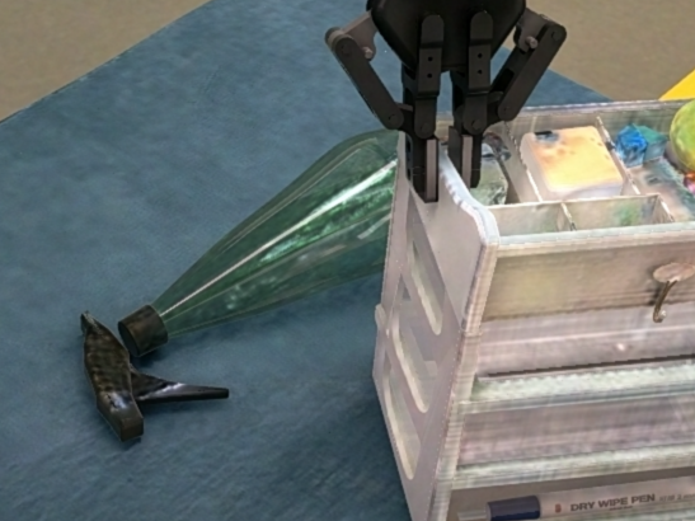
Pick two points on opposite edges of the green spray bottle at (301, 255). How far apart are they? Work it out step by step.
Actual size ~ 7.5 cm
Edge pixels: (261, 206), (329, 289)
Apparent size = sqrt((329 - 261)**2 + (289 - 206)**2) = 107 px
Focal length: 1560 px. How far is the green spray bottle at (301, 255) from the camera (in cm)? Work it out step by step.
Depth = focal length * actual size / apparent size = 1560 * 7.5 / 107 = 109.3 cm
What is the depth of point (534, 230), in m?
0.847
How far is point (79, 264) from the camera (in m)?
1.131
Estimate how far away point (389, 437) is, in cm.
102.2
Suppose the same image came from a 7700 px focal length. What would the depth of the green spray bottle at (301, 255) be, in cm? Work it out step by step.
Depth = focal length * actual size / apparent size = 7700 * 7.5 / 107 = 539.7 cm
